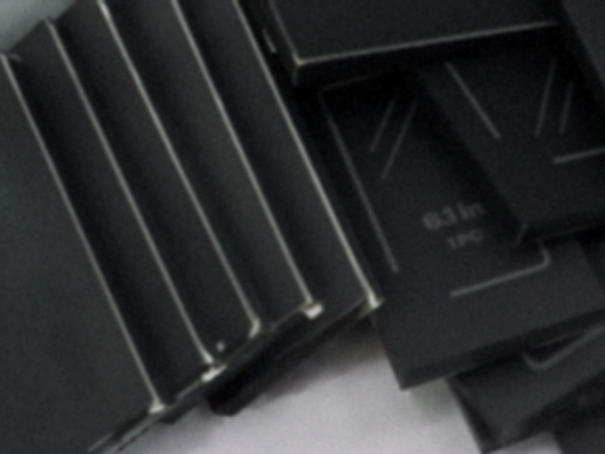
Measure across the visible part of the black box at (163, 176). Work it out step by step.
True size ≈ 2.4 cm
Edges: (143, 187), (193, 162)
Size in pixels = sqrt((193 - 143)^2 + (187 - 162)^2) = 56 px
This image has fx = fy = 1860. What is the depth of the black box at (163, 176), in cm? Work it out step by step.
Distance from the camera = focal length * true size / size in pixels = 1860 * 2.4 / 56 = 79.7 cm
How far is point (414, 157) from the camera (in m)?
0.817
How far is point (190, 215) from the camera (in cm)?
77.5
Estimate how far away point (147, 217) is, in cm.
77.6
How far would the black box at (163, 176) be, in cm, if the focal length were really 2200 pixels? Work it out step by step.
Distance from the camera = focal length * true size / size in pixels = 2200 * 2.4 / 56 = 94.3 cm
